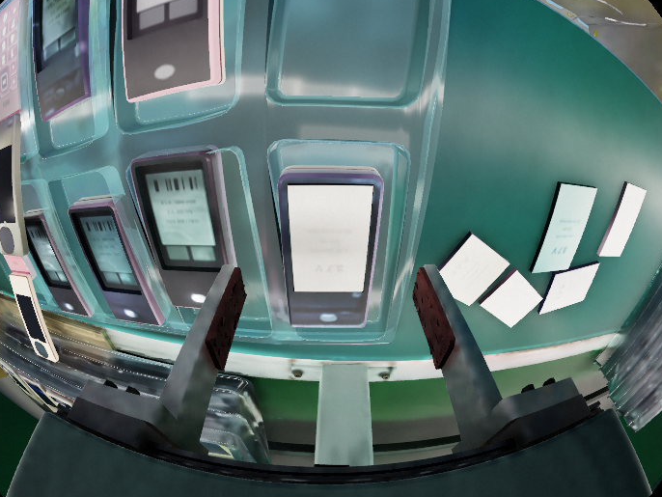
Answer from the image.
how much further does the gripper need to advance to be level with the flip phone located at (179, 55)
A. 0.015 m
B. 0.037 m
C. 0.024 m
B.

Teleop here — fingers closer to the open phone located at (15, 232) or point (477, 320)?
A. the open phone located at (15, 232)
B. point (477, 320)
B.

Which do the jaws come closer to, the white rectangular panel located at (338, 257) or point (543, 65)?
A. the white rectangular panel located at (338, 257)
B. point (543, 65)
A.

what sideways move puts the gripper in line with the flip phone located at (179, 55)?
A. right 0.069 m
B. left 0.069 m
B.

